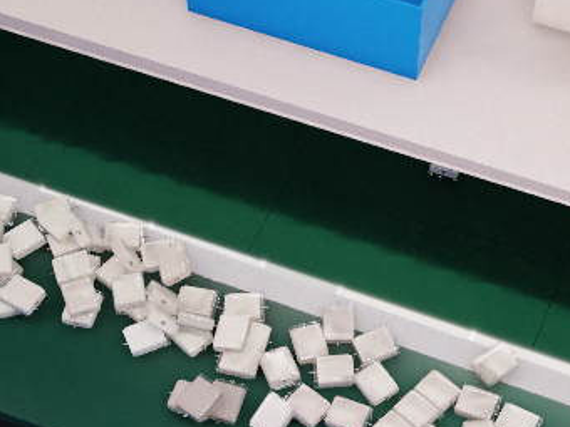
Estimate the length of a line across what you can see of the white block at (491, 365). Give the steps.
Real span ≈ 5.9 cm
Edges: (476, 376), (513, 351)
Apparent span = √((513 − 476)² + (376 − 351)²) = 45 px
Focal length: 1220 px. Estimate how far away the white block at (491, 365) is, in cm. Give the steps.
Depth = focal length × real span ÷ apparent span = 1220 × 5.9 ÷ 45 = 160.0 cm
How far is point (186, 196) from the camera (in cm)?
172.8
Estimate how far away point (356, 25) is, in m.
1.253
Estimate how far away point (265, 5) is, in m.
1.277
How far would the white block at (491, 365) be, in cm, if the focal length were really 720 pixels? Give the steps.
Depth = focal length × real span ÷ apparent span = 720 × 5.9 ÷ 45 = 94.4 cm
